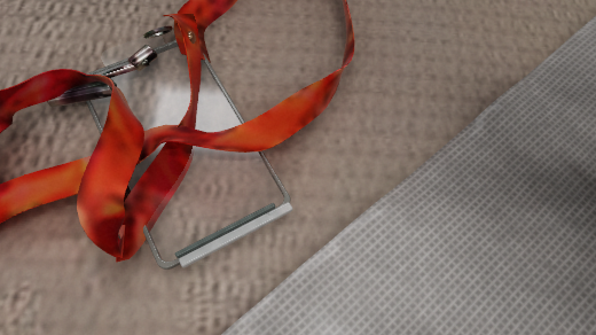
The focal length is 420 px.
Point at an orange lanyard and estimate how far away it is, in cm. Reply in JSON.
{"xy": [228, 186], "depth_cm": 17.2}
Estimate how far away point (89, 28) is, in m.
0.207
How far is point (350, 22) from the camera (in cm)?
19.8
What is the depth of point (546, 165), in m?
0.181
